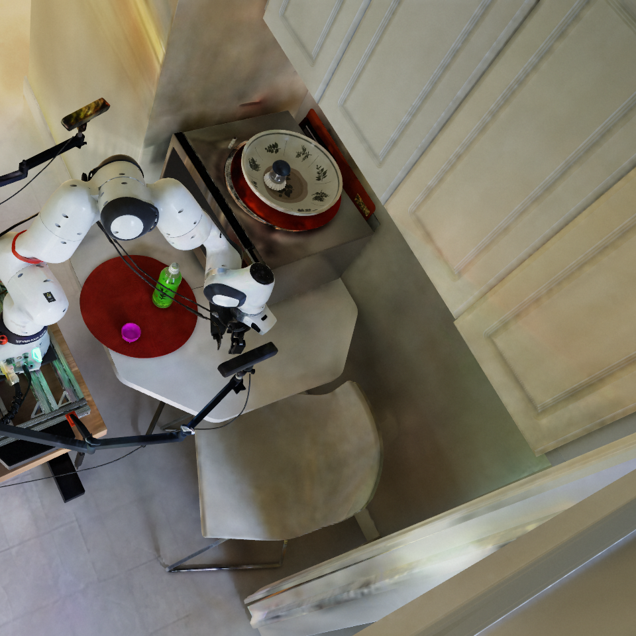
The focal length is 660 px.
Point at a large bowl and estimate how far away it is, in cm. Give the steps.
Location: (307, 186)
Endpoints: (243, 149), (339, 197)
Size in pixels = √((339 − 243)² + (197 − 149)²) = 107 px
True size ≈ 33.0 cm
Distance from the camera = focal length × true size / size in pixels = 660 × 33.0 / 107 = 203.6 cm
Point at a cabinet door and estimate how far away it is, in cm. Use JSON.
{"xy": [415, 75], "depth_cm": 143.9}
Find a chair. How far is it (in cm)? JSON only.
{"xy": [262, 489], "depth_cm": 220.9}
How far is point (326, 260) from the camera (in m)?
2.118
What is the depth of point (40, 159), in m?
1.931
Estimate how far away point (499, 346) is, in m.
1.422
